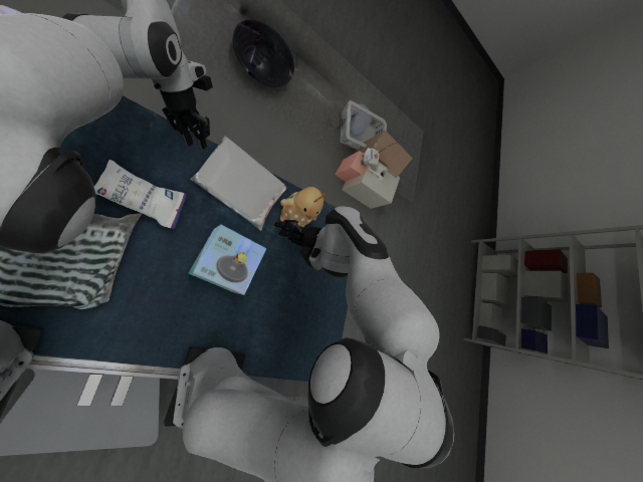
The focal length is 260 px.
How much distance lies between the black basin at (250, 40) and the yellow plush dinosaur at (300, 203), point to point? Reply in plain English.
Roughly 1566mm.
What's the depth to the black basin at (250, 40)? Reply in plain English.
Estimated at 1765mm.
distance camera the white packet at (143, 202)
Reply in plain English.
Depth: 722mm.
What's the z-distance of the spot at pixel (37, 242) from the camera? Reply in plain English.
Estimated at 267mm.
